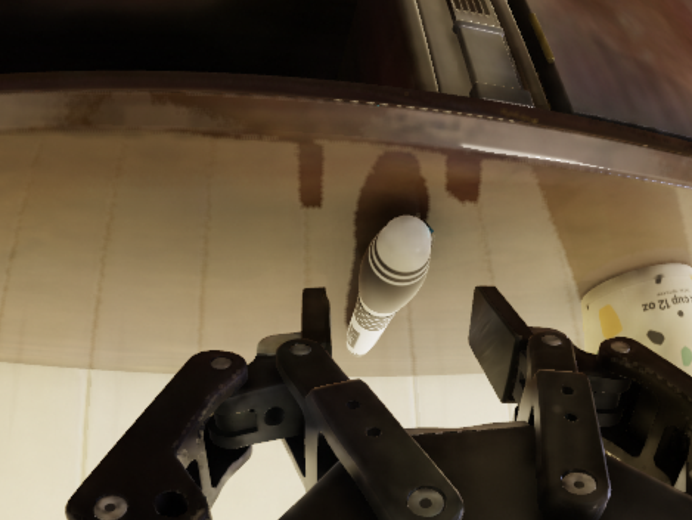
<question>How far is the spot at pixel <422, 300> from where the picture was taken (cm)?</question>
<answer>Approx. 22.5 cm</answer>
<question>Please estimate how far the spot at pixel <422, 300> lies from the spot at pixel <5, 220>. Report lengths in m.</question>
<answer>Approx. 0.166 m</answer>
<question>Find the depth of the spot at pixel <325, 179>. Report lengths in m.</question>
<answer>Approx. 0.135 m</answer>
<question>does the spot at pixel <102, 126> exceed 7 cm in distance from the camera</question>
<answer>Yes</answer>
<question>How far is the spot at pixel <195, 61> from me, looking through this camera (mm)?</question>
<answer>Approx. 242 mm</answer>
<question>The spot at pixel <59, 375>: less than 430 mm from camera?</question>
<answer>Yes</answer>
